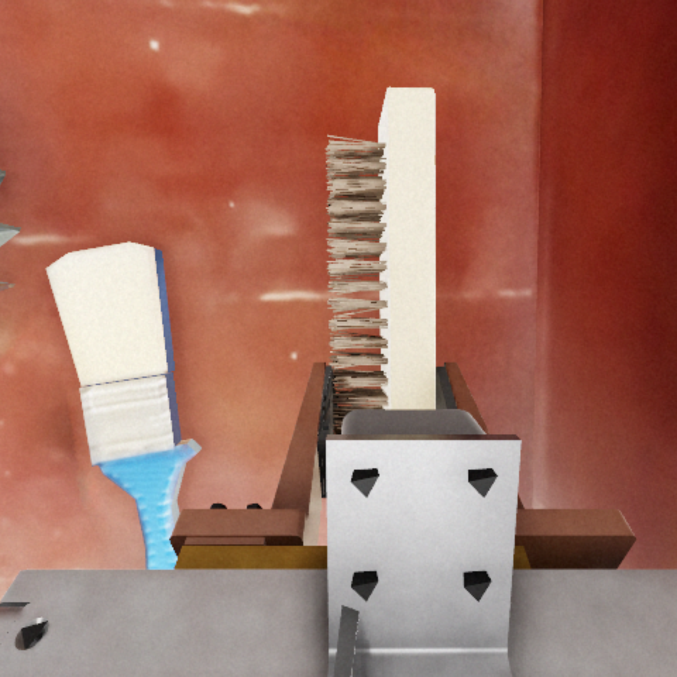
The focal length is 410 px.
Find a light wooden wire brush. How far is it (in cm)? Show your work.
Location: (416, 356)
Edge pixels: (327, 261), (435, 260)
Span in pixels = sqrt((435 - 327)^2 + (261 - 260)^2) = 108 px
Actual span: about 3.6 cm
Depth = focal length * actual span / span in pixels = 410 * 3.6 / 108 = 13.7 cm
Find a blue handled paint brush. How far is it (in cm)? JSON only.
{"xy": [133, 323], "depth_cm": 17.1}
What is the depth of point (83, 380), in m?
0.170
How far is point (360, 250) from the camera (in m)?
0.145
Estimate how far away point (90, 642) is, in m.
0.065
